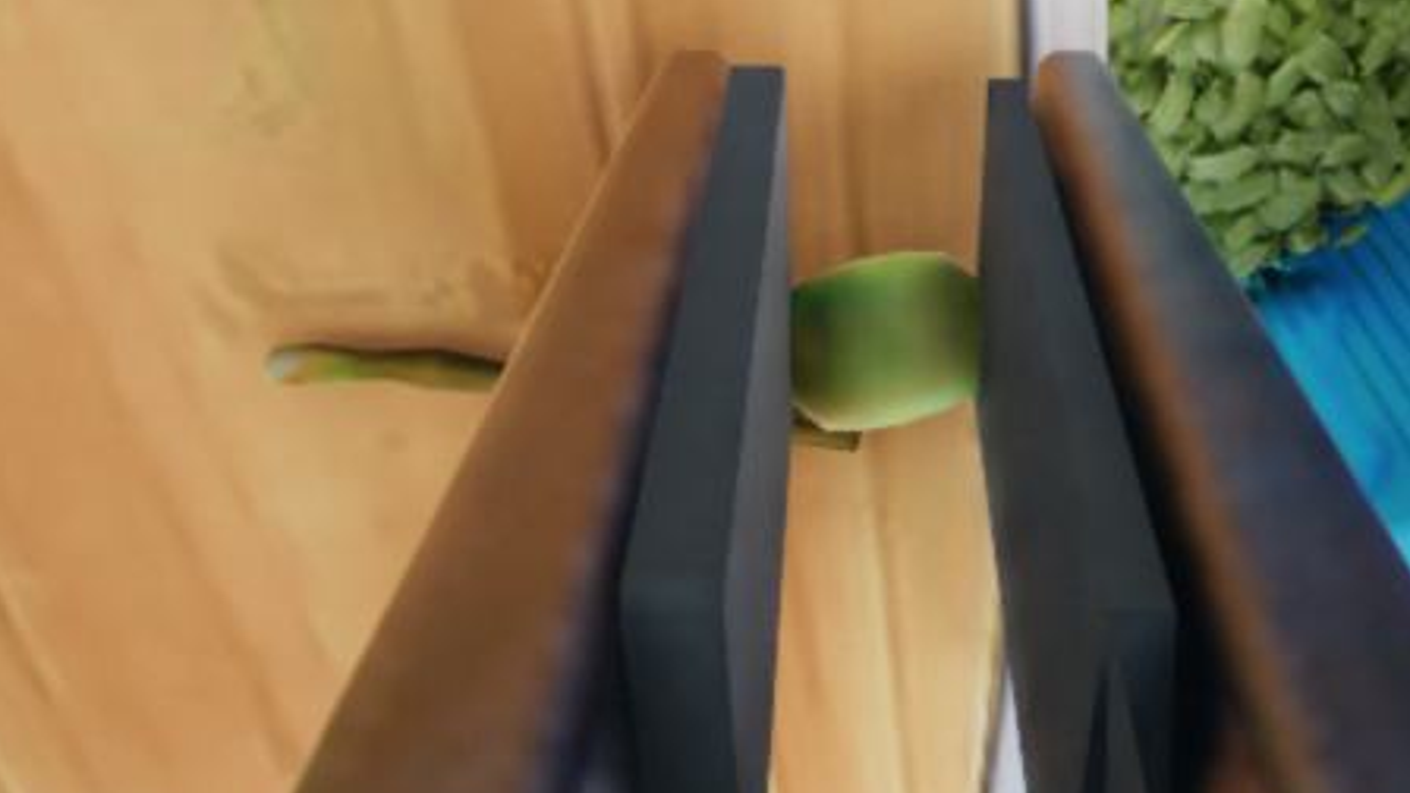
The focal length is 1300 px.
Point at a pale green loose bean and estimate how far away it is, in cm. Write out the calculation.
Pixel: (889, 313)
Edges: (790, 341), (981, 341)
Size in pixels = 981 − 790 = 191 px
True size ≈ 1.1 cm
Depth = focal length × true size ÷ size in pixels = 1300 × 1.1 ÷ 191 = 7.5 cm
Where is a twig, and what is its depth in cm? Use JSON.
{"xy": [344, 366], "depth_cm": 9.4}
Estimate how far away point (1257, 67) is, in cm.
37.5
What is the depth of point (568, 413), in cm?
4.3
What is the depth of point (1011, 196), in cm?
6.2
